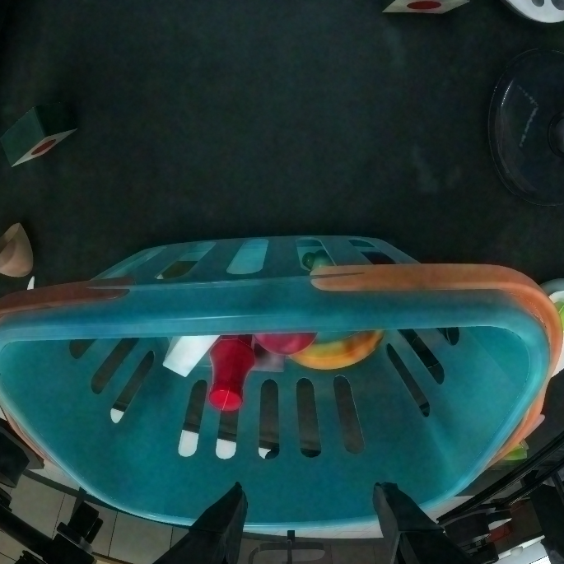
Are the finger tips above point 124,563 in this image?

Yes.

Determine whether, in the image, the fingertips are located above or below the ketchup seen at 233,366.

In the image, the fingertips are below the ketchup seen at 233,366.

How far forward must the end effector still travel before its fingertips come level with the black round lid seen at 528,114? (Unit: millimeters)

About 118 millimeters along the axis.

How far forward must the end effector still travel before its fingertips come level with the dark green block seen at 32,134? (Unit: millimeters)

About 83 millimeters along the axis.

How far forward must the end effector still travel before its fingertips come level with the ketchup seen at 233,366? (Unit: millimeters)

About 88 millimeters along the axis.

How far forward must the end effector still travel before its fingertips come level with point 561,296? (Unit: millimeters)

About 160 millimeters along the axis.

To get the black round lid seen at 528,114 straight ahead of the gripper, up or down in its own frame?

The gripper should go up.

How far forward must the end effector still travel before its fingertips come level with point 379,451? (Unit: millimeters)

About 82 millimeters along the axis.

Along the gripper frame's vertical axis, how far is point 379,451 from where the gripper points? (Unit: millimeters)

The TCP, moving up or down in the end effector's frame to center on point 379,451, needs to go 87 millimeters down.

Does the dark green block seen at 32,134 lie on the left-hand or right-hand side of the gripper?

Confirmed: left.

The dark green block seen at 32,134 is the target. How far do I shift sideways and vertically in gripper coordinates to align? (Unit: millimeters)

Move the gripper 153 millimeters to the left and 139 millimeters up.

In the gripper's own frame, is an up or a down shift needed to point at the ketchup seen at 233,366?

Move down.

